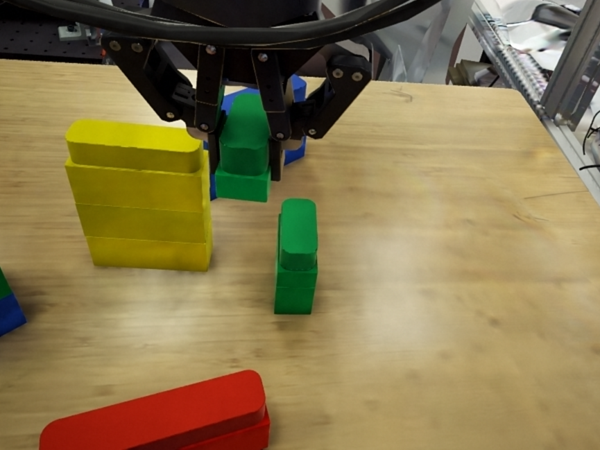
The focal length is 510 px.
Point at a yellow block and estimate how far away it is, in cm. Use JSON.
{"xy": [168, 172], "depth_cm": 37.3}
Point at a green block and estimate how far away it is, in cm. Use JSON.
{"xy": [234, 176], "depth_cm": 30.4}
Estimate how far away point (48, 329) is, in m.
0.389
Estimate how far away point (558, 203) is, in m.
0.596
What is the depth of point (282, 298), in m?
0.414
